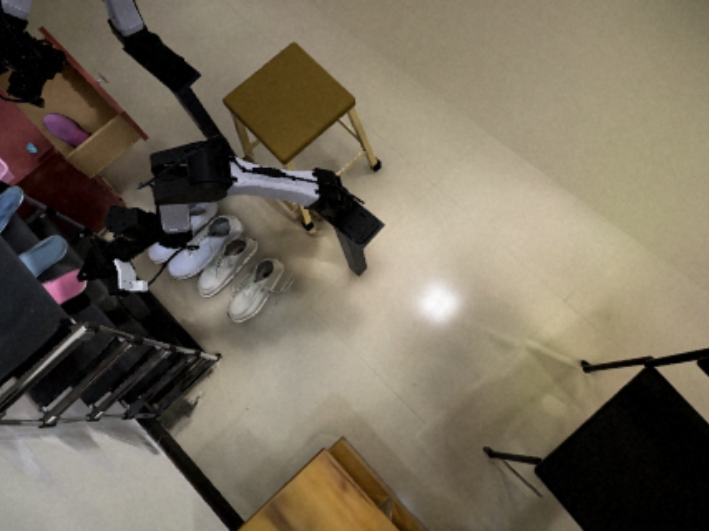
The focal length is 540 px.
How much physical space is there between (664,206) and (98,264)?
169.2cm

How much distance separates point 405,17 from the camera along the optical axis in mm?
2049

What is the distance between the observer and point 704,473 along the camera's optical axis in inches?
44.74

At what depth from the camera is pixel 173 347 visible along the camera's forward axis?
4.670 feet

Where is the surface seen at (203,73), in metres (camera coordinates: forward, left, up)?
(2.064, 0.565, 0.719)

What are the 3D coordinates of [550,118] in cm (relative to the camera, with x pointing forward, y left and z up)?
(188.5, -69.2, 51.9)

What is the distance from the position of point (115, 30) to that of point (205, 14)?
978mm

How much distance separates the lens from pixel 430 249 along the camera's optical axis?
70.90 inches

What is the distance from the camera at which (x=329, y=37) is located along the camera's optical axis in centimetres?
205.6

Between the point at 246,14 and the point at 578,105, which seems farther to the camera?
the point at 246,14

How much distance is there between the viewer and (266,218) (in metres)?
1.89

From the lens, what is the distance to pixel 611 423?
1.18m

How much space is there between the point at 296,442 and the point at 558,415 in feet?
2.65

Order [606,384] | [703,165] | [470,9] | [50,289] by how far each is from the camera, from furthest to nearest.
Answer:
[470,9], [703,165], [606,384], [50,289]

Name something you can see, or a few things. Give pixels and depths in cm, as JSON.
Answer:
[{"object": "black shoe rack", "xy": [2, 329], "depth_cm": 107.9}, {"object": "pink insole", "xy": [63, 294], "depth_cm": 121.8}, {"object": "black chair", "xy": [600, 467], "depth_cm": 116.0}, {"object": "blue-grey insole", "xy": [42, 259], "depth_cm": 129.7}, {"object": "brown stool", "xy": [276, 93], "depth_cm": 149.6}, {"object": "off-white sneaker", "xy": [234, 263], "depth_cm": 177.9}]

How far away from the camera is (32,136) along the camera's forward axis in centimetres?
157.8

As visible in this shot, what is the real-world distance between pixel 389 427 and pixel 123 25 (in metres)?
1.28

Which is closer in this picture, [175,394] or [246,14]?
[175,394]
